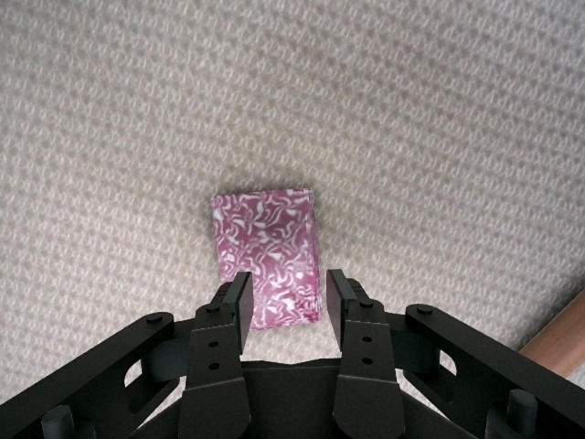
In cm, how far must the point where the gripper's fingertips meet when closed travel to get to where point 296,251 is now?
4.3

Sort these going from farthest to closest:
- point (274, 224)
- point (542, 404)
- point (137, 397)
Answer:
point (274, 224), point (137, 397), point (542, 404)

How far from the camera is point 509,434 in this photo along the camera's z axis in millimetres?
65

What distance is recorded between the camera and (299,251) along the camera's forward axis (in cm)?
18.9

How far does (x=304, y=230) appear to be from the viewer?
0.613 feet

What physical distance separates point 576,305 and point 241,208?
21.8 centimetres

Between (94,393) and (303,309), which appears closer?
(94,393)

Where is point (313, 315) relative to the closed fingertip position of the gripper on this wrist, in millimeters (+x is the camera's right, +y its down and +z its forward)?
(14, 25, 48)

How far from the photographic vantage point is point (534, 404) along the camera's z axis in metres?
0.064

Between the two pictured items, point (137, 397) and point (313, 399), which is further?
point (137, 397)

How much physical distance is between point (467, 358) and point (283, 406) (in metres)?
0.051

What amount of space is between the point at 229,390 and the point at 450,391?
7.2 centimetres

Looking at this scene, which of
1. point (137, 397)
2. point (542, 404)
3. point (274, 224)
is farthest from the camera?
point (274, 224)

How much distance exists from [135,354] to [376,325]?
0.225ft

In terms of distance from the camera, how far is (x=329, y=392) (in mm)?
70

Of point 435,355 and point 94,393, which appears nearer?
point 94,393

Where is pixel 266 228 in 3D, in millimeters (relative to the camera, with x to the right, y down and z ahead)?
(-16, 5, 186)

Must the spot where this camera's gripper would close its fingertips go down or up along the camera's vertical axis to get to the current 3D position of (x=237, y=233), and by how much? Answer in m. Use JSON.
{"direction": "up", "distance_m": 0.027}

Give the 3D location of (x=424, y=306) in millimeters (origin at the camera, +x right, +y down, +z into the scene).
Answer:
(45, 29, 104)

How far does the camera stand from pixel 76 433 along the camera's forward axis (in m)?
0.068

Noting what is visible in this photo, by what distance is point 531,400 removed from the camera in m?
0.065

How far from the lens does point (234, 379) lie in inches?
2.60

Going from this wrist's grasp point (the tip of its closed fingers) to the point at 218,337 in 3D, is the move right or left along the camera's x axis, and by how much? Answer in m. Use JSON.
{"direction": "left", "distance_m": 0.019}

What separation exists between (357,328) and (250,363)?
0.030 m

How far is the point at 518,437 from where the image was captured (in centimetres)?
6.5

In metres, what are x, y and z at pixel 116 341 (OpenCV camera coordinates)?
(-0.052, 0.036, 0.090)

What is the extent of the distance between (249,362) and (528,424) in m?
0.064
